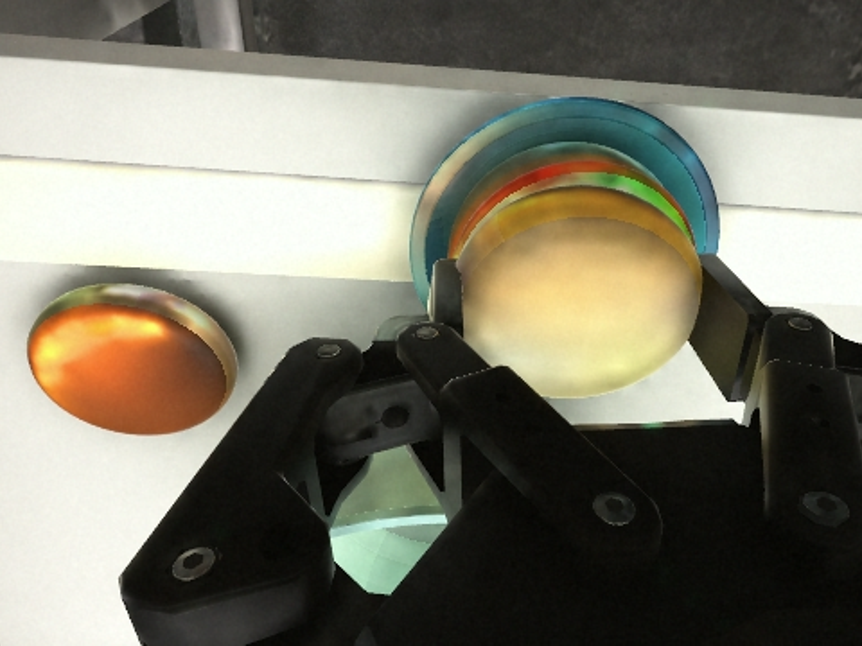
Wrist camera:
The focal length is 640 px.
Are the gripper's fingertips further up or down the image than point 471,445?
Up.

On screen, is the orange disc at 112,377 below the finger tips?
Yes.

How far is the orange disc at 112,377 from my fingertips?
Approximately 16.1 centimeters.

